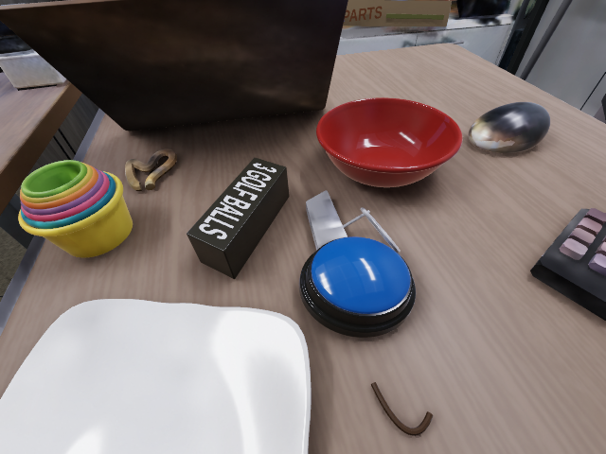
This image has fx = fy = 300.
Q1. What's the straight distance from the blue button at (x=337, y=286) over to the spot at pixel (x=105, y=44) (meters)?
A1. Approx. 0.334 metres.

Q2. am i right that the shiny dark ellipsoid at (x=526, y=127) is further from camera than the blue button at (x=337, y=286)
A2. Yep.

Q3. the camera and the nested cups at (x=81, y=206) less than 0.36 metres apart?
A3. Yep.

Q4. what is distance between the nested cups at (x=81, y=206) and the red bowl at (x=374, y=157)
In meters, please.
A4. Approx. 0.318 metres.

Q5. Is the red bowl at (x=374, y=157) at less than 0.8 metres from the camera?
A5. Yep.

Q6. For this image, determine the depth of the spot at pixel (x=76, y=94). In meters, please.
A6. Approx. 0.487 metres.

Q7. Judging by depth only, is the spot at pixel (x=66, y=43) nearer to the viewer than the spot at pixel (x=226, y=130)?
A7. Yep.

